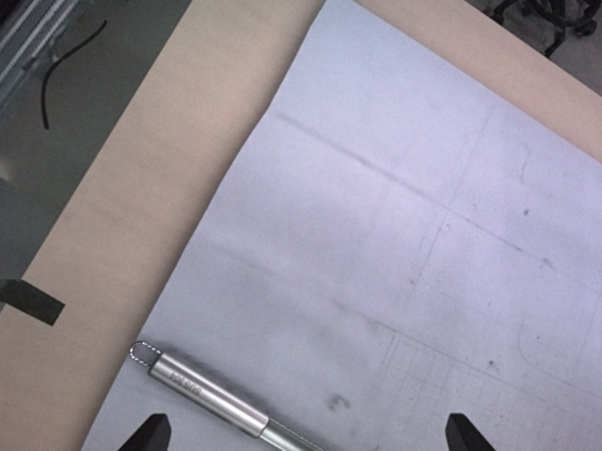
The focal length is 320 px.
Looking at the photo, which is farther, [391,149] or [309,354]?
[391,149]

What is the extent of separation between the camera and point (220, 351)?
265 millimetres

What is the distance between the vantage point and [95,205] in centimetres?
27.5

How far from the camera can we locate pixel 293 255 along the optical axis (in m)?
0.278

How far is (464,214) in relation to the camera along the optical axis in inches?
11.98

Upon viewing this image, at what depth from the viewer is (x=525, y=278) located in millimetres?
311

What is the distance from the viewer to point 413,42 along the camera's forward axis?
0.305 metres

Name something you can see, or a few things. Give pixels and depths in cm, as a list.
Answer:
- spatula (263, 427): 24.9 cm

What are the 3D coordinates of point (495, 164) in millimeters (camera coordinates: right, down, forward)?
(196, -61, 312)

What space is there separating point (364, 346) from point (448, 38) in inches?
12.86

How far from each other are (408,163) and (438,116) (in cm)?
5.9

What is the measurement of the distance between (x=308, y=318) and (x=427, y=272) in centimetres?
11.9

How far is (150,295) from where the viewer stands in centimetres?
27.8

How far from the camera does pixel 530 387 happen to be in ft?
1.005

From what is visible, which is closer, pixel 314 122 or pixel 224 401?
pixel 224 401

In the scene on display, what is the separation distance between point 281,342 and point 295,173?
0.145 m

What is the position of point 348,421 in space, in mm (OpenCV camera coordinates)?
(42, 171, 278)
